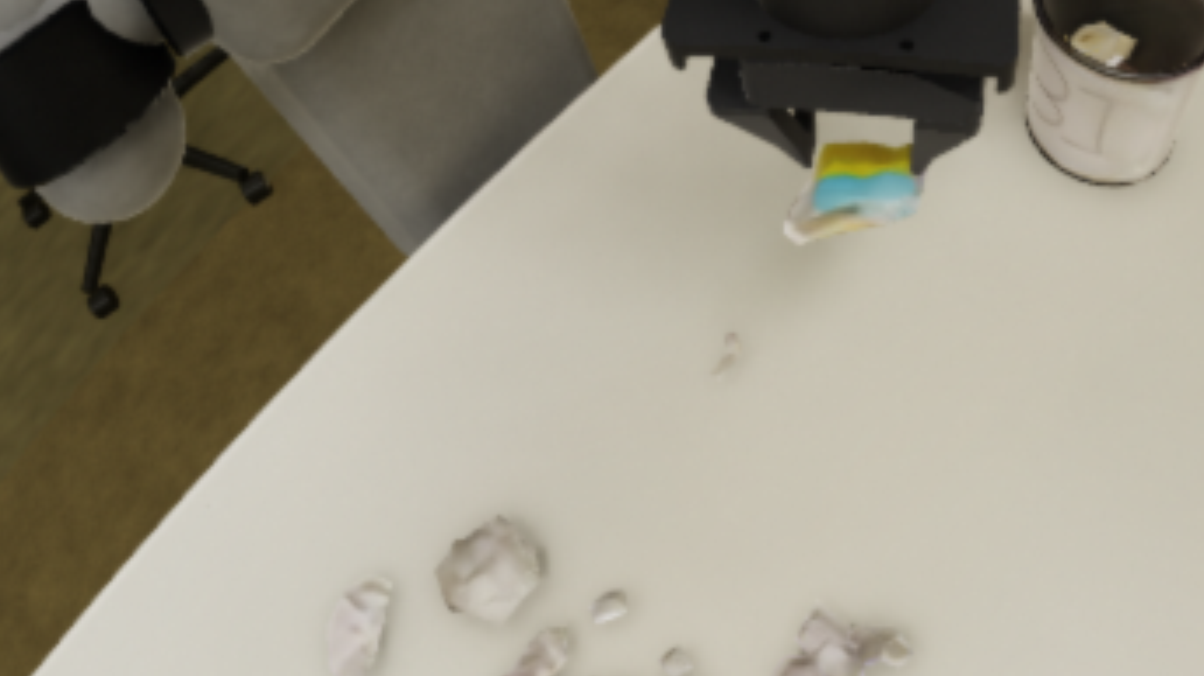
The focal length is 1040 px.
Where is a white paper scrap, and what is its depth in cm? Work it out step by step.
Position in the image: (484, 579)
Endpoints: (455, 612), (520, 532)
Apparent span = √((520 − 455)² + (612 − 532)²) = 103 px
Physical span ≈ 5.0 cm
Distance = focal length × physical span ÷ apparent span = 1040 × 5.0 ÷ 103 = 50.5 cm
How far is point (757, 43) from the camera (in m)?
0.274
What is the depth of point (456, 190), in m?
0.596
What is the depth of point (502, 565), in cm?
48.1
